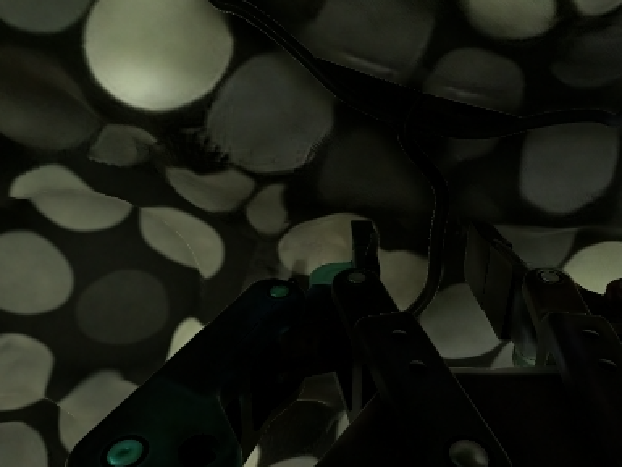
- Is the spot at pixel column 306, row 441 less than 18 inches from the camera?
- yes
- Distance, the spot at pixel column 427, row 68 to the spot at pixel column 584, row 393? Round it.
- about 5 inches
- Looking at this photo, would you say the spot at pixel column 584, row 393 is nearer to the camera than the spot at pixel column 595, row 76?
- yes
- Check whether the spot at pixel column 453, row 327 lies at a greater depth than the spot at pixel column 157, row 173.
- yes
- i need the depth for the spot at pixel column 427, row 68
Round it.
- about 7 inches
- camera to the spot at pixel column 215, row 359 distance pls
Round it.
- about 4 inches
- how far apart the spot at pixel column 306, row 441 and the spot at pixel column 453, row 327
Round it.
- about 4 inches
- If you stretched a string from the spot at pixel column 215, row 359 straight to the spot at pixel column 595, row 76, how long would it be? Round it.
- about 7 inches
